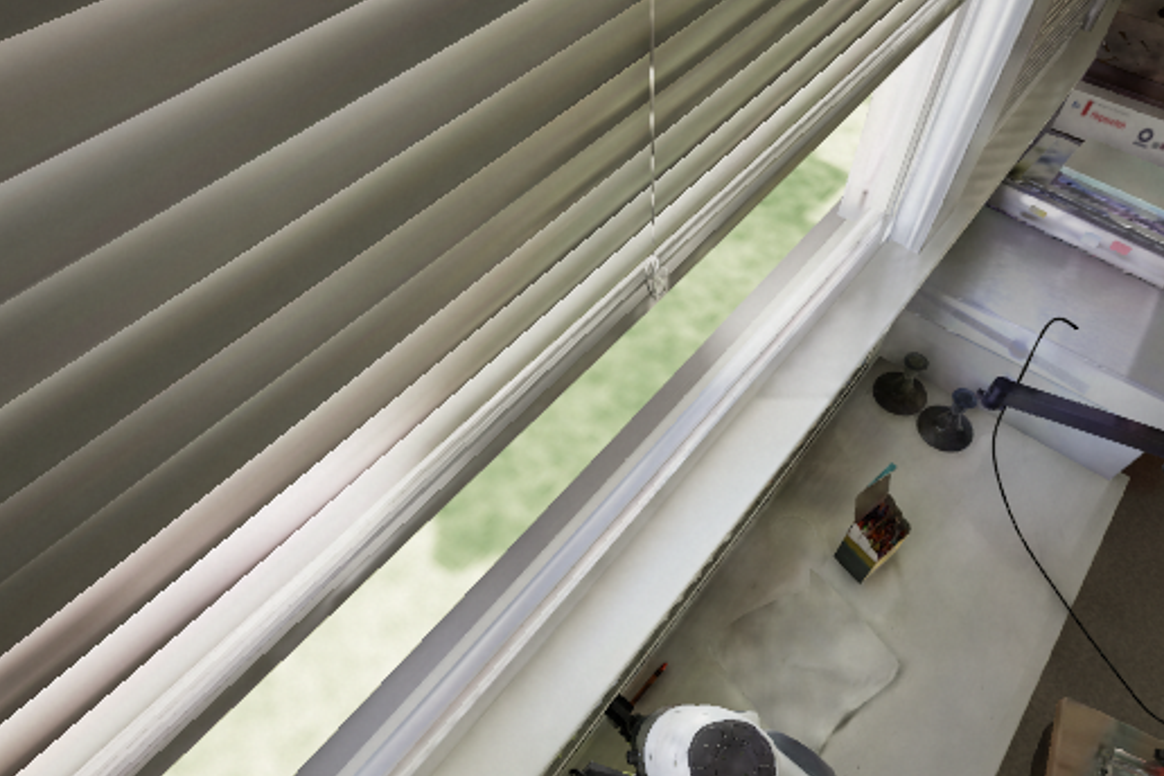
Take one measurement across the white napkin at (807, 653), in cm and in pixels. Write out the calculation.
True size ~ 20.0 cm
Edges: (753, 705), (853, 611)
Size in the image = sqrt((853 - 753)**2 + (705 - 611)**2) = 137 px
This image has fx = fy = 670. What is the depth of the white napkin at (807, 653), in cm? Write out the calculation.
Distance from the camera = focal length * true size / size in the image = 670 * 20.0 / 137 = 97.8 cm
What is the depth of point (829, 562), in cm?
101.7
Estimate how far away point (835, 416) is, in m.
1.157
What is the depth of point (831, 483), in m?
1.088
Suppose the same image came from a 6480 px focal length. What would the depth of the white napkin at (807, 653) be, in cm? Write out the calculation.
Distance from the camera = focal length * true size / size in the image = 6480 * 20.0 / 137 = 946.0 cm
